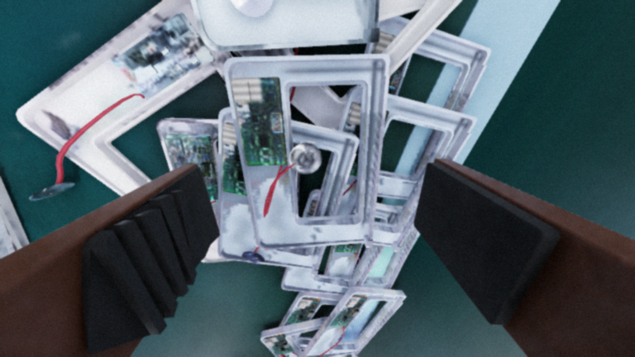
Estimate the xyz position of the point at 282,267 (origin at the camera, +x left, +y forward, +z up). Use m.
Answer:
(0.024, 0.135, -0.061)

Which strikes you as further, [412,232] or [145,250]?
[412,232]

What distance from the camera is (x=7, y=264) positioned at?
2.6 cm

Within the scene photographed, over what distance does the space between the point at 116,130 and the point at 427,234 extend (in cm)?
14.3

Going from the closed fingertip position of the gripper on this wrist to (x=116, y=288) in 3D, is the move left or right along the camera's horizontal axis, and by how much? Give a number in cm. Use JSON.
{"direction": "left", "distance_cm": 3.6}

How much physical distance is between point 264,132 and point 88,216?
0.060 metres

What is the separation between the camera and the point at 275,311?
18.1 centimetres

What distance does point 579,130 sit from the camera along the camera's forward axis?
145 mm

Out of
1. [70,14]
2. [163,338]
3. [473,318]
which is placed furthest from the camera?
[473,318]

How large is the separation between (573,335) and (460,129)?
92 mm

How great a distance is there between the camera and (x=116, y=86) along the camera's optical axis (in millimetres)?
88

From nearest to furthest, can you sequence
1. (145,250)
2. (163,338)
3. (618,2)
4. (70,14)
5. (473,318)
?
(145,250) < (70,14) < (618,2) < (163,338) < (473,318)

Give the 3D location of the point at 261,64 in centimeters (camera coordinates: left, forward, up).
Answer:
(2.2, 7.8, 4.5)

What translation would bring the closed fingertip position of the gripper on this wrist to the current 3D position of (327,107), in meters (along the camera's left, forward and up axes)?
(-0.005, 0.031, 0.043)

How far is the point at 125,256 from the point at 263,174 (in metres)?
0.064

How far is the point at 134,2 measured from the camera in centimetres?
7.9

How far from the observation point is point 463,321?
25.5cm

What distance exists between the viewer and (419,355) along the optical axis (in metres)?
0.283

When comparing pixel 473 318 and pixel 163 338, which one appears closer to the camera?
pixel 163 338

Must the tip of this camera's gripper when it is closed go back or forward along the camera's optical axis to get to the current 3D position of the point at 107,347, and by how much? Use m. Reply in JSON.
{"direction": "back", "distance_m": 0.035}

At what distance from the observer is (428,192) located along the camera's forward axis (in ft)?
0.210

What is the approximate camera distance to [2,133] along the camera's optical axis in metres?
0.092

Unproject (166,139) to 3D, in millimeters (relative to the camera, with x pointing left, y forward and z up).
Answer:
(70, 91, 18)

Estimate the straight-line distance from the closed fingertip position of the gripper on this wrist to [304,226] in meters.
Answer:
0.042

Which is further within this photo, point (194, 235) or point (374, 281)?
point (374, 281)

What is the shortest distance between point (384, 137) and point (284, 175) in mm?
66
